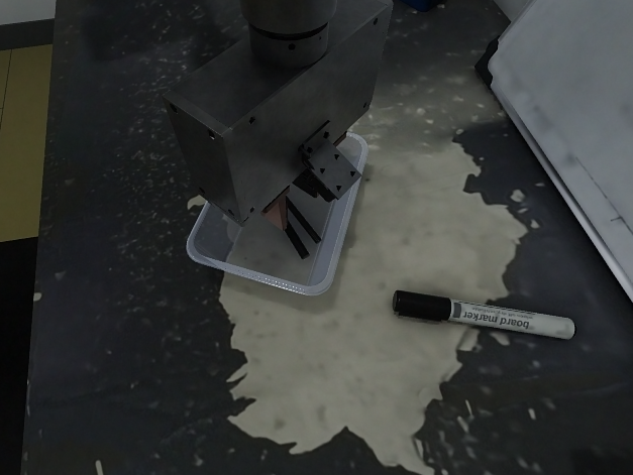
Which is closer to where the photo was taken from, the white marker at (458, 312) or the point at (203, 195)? That would be the point at (203, 195).
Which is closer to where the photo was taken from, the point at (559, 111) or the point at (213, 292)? That would be the point at (213, 292).
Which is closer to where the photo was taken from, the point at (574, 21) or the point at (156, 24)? That would be the point at (574, 21).
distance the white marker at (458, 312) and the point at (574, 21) roughly 307 millimeters
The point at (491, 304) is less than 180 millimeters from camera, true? Nope
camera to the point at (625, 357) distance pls 335 millimeters, roughly.
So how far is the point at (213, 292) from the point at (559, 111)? Just about 386 millimeters.
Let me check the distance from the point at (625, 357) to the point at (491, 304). roughly 111 millimeters
